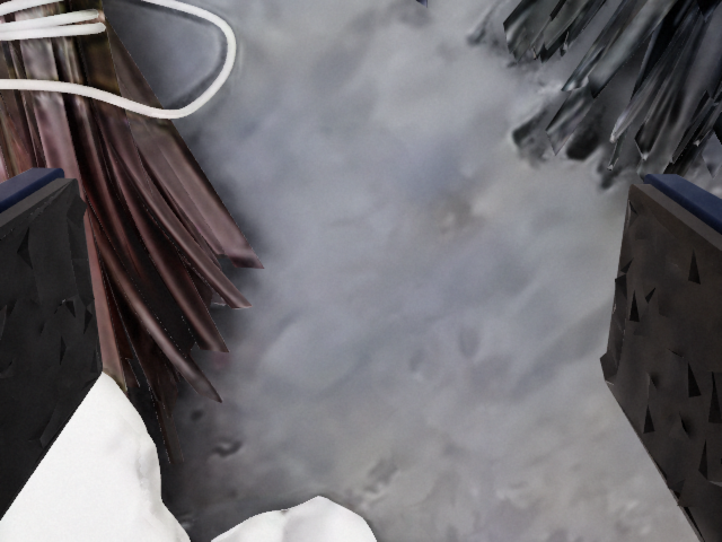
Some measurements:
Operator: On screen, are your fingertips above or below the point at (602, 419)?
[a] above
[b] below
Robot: a
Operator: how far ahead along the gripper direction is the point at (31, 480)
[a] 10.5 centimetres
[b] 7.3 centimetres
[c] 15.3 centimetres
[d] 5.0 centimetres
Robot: b
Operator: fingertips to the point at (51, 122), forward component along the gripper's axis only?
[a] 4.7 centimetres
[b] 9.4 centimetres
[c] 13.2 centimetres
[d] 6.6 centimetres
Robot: b
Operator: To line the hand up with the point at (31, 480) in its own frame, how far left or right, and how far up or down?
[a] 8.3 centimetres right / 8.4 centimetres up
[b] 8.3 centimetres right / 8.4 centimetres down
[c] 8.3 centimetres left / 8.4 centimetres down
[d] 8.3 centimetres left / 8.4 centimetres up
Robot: c
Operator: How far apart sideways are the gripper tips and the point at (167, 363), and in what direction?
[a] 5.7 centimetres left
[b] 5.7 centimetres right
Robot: a
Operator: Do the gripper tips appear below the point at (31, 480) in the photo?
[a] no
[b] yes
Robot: a
